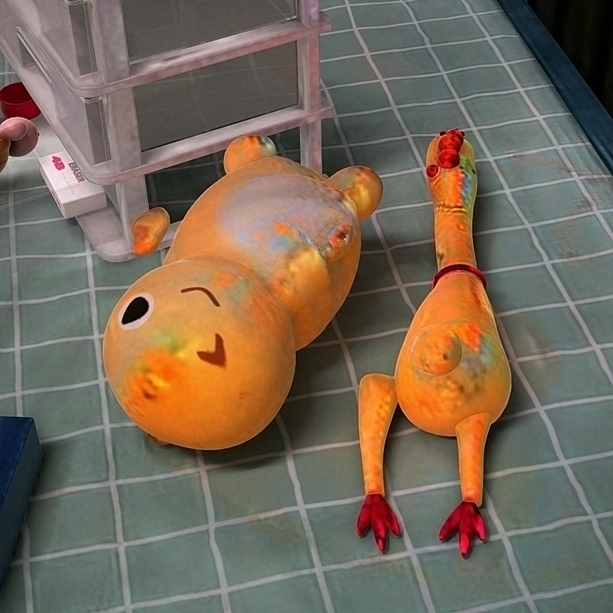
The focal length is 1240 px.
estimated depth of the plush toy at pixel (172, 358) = 61 centimetres.
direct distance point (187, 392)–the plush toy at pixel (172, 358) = 2 centimetres.
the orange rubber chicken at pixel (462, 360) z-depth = 65 centimetres.
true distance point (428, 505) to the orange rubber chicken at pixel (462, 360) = 8 centimetres.
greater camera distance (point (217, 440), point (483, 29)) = Point (483, 29).
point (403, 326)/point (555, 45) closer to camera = Point (403, 326).
